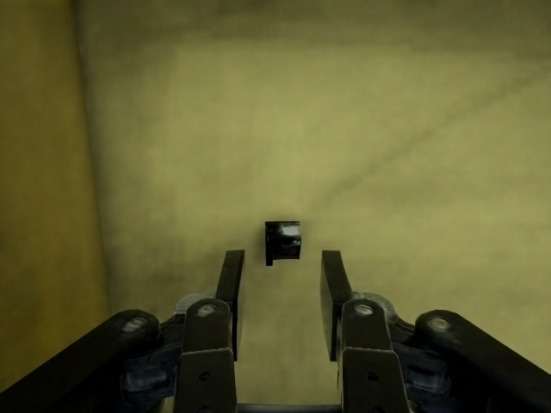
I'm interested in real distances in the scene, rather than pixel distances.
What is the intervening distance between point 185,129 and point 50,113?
0.172 ft

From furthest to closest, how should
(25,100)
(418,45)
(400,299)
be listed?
(400,299)
(418,45)
(25,100)

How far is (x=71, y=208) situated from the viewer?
16.6 cm

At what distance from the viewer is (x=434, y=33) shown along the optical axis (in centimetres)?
16.2

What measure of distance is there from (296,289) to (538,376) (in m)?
0.13

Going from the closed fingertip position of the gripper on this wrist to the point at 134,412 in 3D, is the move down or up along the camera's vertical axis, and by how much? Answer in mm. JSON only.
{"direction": "down", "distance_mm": 28}

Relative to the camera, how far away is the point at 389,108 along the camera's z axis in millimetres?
174

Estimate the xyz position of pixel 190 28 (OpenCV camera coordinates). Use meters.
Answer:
(-0.034, -0.071, 0.162)

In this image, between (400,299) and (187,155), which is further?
(400,299)

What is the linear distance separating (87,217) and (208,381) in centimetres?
12.7

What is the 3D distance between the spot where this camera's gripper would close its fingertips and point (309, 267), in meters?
0.05

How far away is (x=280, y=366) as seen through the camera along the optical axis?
0.23 m

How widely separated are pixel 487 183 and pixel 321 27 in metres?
0.10

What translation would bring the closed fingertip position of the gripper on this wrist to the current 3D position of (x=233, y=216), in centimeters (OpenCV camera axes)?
(-2.3, -2.1, 3.8)

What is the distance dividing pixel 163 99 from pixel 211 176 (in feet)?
0.13

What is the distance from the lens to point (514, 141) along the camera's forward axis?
7.10 inches

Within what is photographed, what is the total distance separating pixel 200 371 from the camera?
0.08m

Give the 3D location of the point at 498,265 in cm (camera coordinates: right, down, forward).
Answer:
(11.3, 3.0, 20.7)

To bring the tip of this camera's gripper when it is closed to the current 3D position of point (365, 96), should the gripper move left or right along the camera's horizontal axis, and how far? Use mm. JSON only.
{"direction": "right", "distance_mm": 35}

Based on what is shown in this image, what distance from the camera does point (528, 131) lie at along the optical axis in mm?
179

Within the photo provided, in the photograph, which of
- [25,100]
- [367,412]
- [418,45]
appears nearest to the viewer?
[367,412]

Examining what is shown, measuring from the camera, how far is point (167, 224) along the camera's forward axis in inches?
7.75

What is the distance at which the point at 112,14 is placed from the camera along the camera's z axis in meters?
0.16

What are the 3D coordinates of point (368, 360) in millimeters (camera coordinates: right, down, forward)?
(19, 32, 85)

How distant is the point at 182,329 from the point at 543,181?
0.17 metres

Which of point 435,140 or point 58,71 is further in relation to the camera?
point 435,140

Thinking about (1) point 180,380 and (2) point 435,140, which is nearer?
(1) point 180,380
